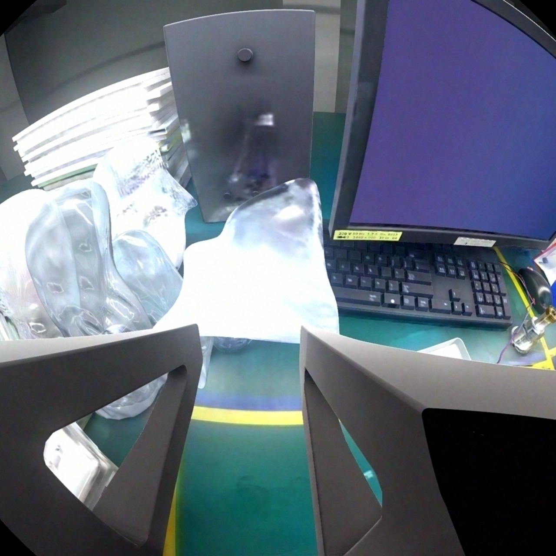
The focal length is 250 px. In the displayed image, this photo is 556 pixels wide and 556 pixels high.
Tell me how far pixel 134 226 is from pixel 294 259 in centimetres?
22.0

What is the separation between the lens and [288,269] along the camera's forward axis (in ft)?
0.626

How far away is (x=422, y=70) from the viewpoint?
0.410 feet

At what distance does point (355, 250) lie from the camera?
0.337m

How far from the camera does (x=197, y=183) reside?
0.366 m

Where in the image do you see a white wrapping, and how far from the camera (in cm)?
(264, 273), 19.0 cm

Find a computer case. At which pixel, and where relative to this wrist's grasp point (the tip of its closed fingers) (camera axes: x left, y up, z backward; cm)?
(218, 72), offset (6.5, 27.5, -16.0)

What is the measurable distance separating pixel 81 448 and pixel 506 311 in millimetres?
514

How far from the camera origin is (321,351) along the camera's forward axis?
0.042 metres

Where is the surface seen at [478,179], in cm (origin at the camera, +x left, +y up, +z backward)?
(-21.8, 10.8, -20.1)

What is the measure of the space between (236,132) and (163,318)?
26.7 centimetres

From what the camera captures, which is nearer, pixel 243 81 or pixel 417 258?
pixel 243 81

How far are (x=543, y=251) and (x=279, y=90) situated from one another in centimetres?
61.1

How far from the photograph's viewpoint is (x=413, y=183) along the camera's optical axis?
0.713 ft

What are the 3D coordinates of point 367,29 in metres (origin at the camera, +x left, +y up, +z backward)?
(-0.061, 0.168, -0.104)

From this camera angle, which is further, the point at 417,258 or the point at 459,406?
the point at 417,258

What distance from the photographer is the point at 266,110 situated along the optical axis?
0.282 m

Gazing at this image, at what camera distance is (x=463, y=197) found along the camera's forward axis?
0.224 m

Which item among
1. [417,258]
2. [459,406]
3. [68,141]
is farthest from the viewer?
[68,141]
